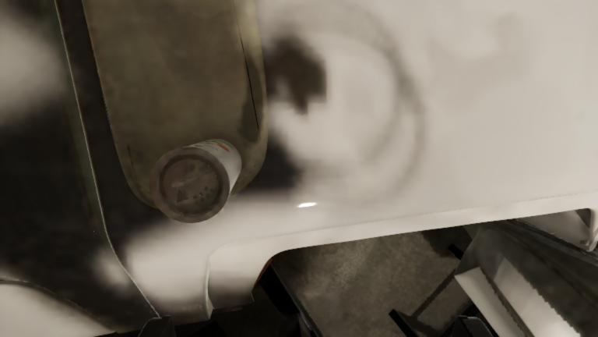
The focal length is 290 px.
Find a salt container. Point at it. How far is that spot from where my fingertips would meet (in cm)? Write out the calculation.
Where the fingertips would meet: at (311, 304), depth ≈ 10.4 cm
Salt container: at (178, 175), depth ≈ 15.7 cm
Forward = object depth - fingertip depth = 15.7 - 10.4 = 5.3 cm
Right of the fingertips ≈ -7.0 cm
Down from the fingertips ≈ -4.5 cm
Straight-line distance = √(forward² + right² + down²) = √(5.3² + (-7.0)² + (-4.5)²) = 9.9 cm
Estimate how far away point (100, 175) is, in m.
0.243
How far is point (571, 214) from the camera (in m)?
0.421
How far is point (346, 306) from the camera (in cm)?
131.1
